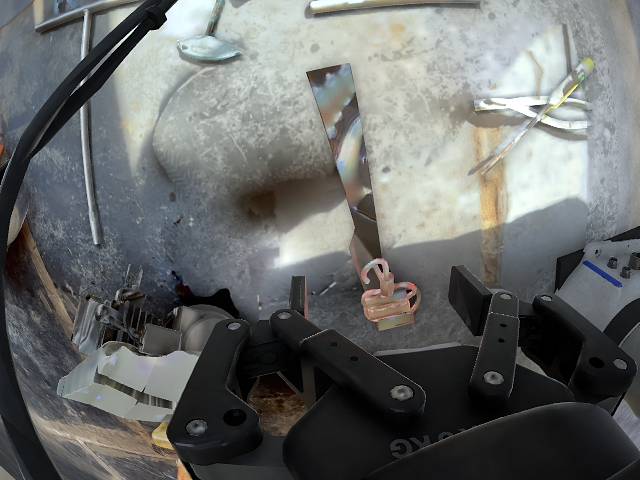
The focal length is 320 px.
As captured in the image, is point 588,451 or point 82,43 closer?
point 588,451

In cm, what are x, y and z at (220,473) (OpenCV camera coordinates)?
(-2.5, 5.9, 6.5)

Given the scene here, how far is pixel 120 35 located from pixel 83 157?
357 mm

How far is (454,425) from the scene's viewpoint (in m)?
0.065

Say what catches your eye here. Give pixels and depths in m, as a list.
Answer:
- brown strap (339, 103): 0.308 m
- screwdriver (561, 96): 0.267 m
- pliers (522, 105): 0.288 m

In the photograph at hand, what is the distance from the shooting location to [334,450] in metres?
0.062

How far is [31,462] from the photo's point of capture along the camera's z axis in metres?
0.021

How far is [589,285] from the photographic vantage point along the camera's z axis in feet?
1.070

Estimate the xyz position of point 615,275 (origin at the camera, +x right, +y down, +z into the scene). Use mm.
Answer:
(398, 48, 304)

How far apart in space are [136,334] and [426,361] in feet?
0.922

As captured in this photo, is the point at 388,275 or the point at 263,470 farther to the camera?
the point at 388,275

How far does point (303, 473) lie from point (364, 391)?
0.025 metres

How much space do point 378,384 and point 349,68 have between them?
0.996 feet

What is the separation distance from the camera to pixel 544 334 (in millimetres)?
109

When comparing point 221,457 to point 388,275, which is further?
point 388,275

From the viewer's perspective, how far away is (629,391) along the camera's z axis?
216 millimetres

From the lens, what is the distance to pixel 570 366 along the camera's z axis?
93mm

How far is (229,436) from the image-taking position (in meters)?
0.063
